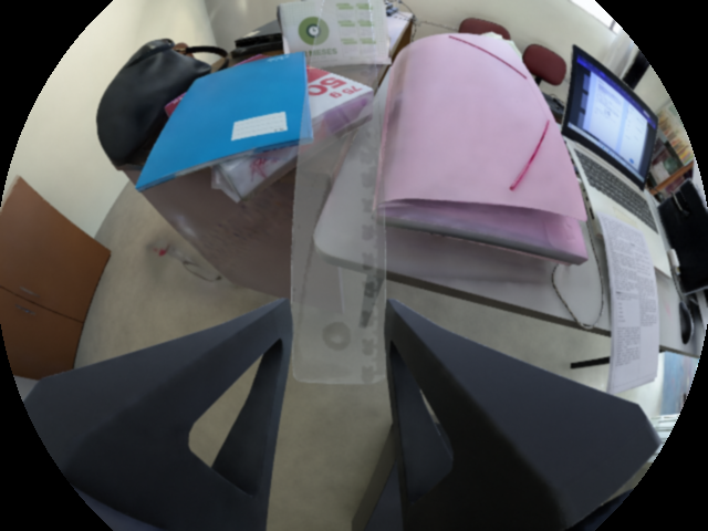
the black handbag at (163, 74) depth = 27.8 cm
the blue notebook at (247, 118) depth estimate = 21.6 cm
the pink elastic folder at (495, 148) distance to camera = 18.4 cm
